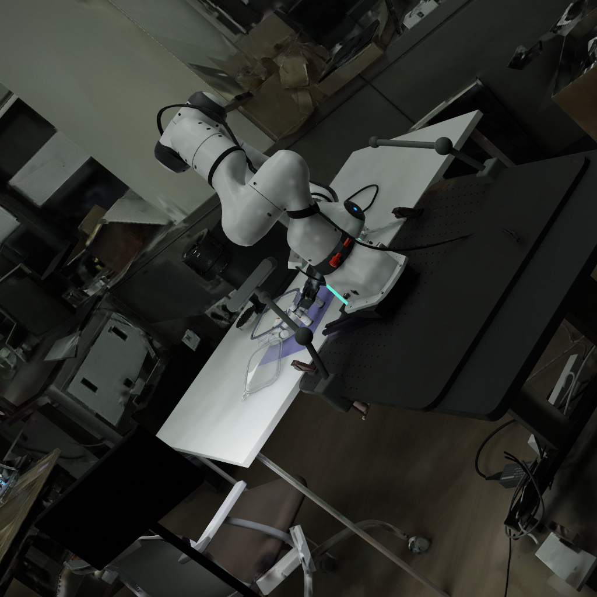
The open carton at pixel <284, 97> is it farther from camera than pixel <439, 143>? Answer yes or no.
Yes
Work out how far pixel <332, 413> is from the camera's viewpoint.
4.86 m
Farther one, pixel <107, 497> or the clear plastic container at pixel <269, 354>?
The clear plastic container at pixel <269, 354>
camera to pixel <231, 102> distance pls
4.79 m
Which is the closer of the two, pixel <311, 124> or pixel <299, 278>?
Pixel <299, 278>
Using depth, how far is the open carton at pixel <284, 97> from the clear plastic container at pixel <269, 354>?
1.67 m
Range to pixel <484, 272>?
2.64 m
